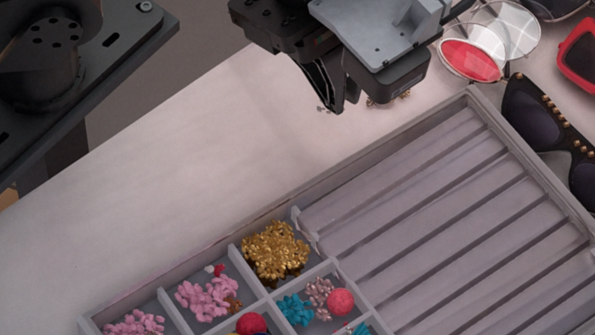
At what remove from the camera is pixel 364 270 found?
112.9 centimetres

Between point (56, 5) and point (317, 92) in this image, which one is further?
point (317, 92)

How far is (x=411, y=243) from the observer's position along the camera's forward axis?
1141mm

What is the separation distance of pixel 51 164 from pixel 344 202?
0.23m

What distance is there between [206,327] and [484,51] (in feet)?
0.96

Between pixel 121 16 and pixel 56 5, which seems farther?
pixel 121 16

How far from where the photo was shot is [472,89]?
3.924 ft

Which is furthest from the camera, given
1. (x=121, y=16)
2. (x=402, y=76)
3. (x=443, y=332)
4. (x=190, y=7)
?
(x=190, y=7)

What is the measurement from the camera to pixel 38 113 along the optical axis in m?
1.18

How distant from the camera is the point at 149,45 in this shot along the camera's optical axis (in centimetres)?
122.2

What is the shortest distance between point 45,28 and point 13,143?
0.12 metres

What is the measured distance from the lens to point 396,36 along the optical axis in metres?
1.04

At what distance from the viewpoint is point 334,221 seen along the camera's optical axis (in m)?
1.15

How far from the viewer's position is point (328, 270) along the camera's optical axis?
113.9cm

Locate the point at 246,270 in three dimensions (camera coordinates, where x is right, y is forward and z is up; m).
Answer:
(-0.033, 1.127, -0.068)

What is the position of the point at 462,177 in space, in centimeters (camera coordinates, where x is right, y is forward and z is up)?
(11.3, 117.0, -0.6)

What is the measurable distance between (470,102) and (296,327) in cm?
20.7
